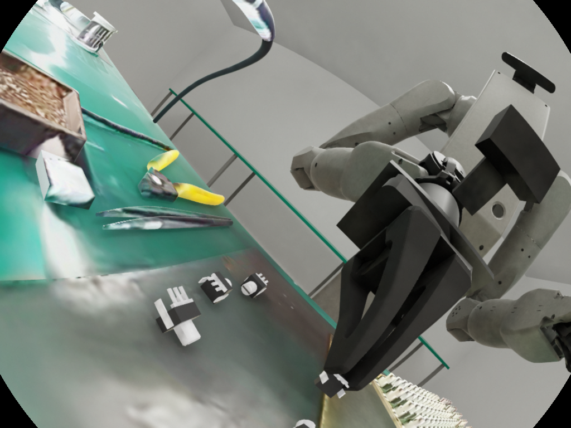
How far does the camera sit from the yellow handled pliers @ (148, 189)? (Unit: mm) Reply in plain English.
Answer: It's 105 millimetres away.
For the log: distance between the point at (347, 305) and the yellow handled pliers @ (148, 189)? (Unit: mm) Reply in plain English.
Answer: approx 119 millimetres
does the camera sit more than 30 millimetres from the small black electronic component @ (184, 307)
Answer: Yes
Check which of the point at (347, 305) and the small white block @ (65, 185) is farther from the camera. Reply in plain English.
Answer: the point at (347, 305)
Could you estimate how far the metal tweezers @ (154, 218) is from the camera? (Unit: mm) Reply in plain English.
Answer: Roughly 91 millimetres from the viewpoint.
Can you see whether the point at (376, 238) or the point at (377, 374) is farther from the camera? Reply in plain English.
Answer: The point at (376, 238), by depth.
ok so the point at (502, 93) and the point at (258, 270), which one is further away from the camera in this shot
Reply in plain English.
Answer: The point at (502, 93) is more distant.
